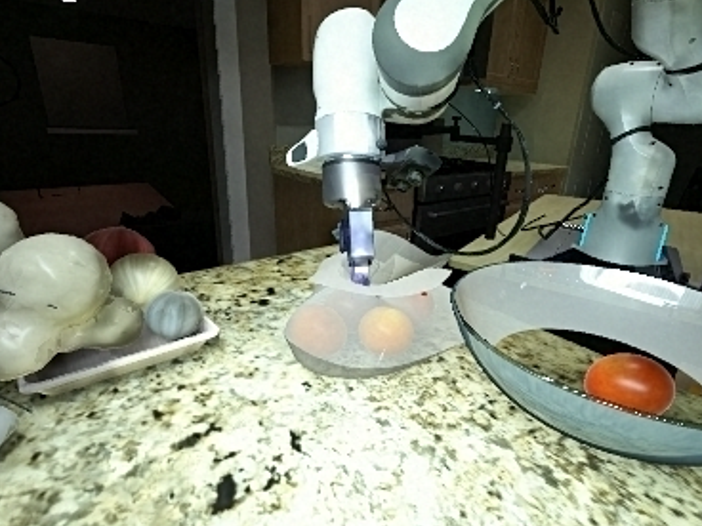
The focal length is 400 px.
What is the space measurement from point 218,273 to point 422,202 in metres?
1.422

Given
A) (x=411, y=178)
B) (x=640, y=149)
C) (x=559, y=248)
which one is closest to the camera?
(x=411, y=178)

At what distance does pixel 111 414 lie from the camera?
0.370 meters

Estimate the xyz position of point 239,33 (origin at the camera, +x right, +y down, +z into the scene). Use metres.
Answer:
(-0.488, -1.017, 1.844)

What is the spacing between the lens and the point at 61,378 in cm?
37.1

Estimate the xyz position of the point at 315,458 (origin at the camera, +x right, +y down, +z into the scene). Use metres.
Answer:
(-0.027, 0.156, 0.323)

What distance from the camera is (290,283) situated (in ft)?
2.170

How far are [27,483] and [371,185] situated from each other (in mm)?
404

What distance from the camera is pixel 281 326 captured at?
52.4 centimetres

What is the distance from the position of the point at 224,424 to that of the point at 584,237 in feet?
2.762

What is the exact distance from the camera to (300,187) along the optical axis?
1.941 metres

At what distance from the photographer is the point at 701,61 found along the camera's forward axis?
0.643m

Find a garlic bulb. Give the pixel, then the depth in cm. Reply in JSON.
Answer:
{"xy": [178, 315], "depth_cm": 44.2}

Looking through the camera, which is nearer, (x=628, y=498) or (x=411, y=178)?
(x=628, y=498)

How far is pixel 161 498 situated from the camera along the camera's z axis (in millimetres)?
290

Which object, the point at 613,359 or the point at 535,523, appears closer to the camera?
the point at 535,523

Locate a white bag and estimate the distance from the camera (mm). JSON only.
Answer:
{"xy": [405, 330], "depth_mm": 431}

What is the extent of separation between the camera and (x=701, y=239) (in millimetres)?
1187

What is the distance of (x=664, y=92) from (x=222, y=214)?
1.873 meters
